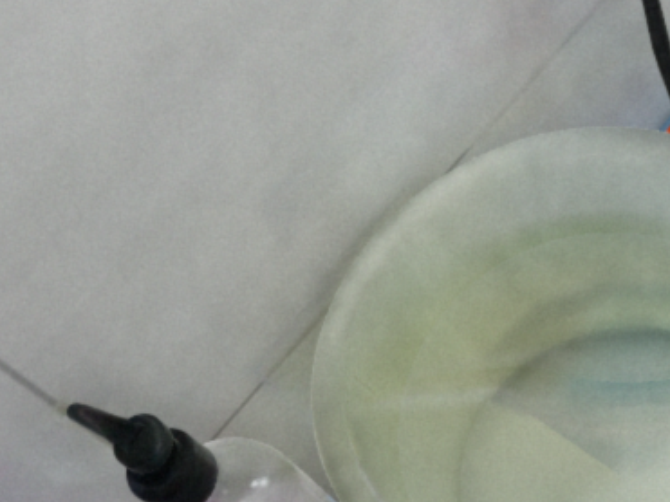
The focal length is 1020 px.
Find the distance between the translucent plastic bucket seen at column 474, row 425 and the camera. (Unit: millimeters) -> about 531 millimeters
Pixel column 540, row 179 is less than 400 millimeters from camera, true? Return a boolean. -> false
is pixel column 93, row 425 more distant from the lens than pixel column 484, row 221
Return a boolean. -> false
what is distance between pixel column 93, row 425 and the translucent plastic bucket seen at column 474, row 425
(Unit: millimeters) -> about 221 millimeters
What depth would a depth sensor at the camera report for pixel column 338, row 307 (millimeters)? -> about 515 millimeters
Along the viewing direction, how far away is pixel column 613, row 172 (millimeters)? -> about 522 millimeters
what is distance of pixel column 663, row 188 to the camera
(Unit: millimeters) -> about 515 millimeters
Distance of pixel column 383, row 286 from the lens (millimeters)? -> about 531 millimeters
